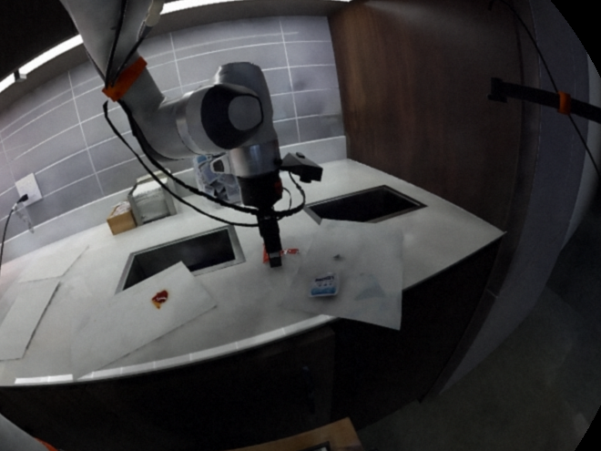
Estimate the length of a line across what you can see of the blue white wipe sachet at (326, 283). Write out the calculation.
Real span ≈ 4.9 cm
Edges: (308, 285), (339, 283)
Apparent span = √((339 - 308)² + (285 - 283)²) = 31 px
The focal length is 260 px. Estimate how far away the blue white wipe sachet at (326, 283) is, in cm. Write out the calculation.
Distance = focal length × real span / apparent span = 260 × 4.9 / 31 = 41.1 cm
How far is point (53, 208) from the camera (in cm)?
81.5
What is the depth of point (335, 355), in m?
0.405
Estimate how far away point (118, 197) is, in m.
0.873
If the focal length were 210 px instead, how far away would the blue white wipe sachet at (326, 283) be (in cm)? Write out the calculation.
Distance = focal length × real span / apparent span = 210 × 4.9 / 31 = 33.2 cm
